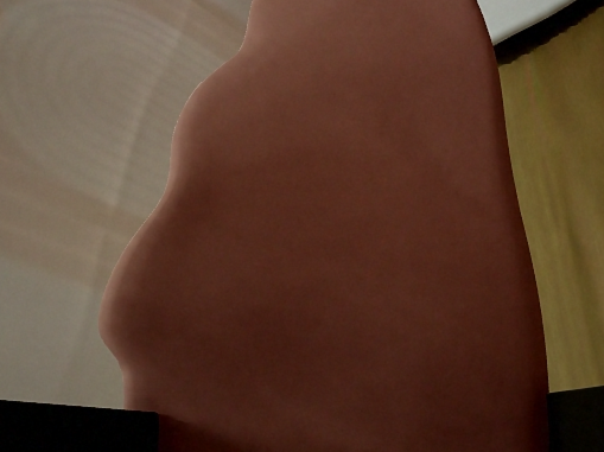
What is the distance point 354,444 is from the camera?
70 mm

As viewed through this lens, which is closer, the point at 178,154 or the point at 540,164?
the point at 178,154

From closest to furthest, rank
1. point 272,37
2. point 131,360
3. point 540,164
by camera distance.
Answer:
point 131,360, point 272,37, point 540,164

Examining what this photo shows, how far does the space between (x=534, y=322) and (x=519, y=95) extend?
0.222 meters

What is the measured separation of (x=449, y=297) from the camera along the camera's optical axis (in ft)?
0.263

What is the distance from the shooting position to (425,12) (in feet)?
0.346

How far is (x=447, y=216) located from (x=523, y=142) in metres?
0.199

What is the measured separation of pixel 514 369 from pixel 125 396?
5.1 cm

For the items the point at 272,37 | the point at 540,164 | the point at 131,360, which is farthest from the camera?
the point at 540,164

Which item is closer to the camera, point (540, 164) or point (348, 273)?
point (348, 273)

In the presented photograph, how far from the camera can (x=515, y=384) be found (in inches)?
3.08

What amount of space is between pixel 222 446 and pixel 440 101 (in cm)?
6.3

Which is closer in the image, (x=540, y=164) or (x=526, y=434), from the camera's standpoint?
(x=526, y=434)

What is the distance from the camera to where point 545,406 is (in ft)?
0.259

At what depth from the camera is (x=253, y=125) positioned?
8.4 centimetres

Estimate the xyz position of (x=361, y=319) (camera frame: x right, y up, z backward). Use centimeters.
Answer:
(0.8, -1.2, -7.5)

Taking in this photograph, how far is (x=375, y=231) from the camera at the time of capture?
0.081 m

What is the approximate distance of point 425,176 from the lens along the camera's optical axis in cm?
8.8

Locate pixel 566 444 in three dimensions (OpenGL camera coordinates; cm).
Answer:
(3.4, -2.8, -7.3)

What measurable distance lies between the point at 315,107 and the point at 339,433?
0.048 meters

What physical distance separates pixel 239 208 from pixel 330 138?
0.065 feet

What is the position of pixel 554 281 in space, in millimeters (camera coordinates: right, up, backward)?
(98, -22, -226)

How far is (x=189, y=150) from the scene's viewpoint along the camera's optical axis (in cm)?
7.8
